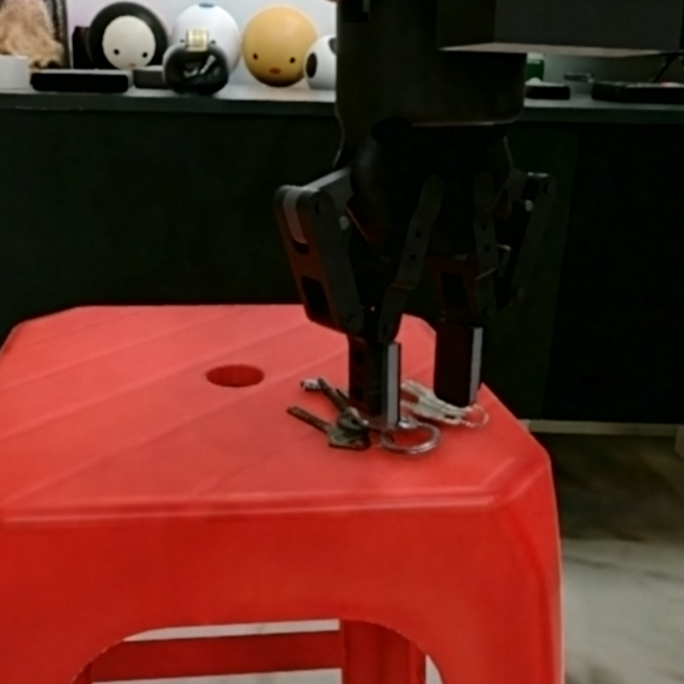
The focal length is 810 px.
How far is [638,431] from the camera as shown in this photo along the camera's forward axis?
1.468 metres

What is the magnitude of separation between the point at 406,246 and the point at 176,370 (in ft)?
0.607

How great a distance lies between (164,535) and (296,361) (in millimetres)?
177

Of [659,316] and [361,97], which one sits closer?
[361,97]

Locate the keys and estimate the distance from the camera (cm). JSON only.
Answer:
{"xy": [343, 435], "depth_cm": 37.9}

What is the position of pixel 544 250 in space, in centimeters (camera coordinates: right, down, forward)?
(21.3, -9.9, 88.2)

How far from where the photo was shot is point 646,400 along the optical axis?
0.946m

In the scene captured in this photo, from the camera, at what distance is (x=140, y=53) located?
106.6 cm

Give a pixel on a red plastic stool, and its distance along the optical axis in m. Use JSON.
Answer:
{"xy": [19, 535], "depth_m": 0.302}

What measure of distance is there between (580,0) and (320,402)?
0.753 ft

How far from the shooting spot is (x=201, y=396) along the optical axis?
41.6 centimetres

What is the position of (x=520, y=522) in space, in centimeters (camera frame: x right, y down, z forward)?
(7.3, 7.4, 34.7)

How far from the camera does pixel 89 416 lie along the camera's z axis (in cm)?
38.5

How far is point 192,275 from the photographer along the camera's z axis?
0.864m

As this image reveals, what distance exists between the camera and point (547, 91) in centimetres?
97.9

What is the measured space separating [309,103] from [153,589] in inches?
23.58

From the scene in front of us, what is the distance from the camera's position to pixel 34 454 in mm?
345

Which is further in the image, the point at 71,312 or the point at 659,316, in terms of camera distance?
the point at 659,316

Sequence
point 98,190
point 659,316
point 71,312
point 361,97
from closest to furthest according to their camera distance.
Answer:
point 361,97, point 71,312, point 98,190, point 659,316
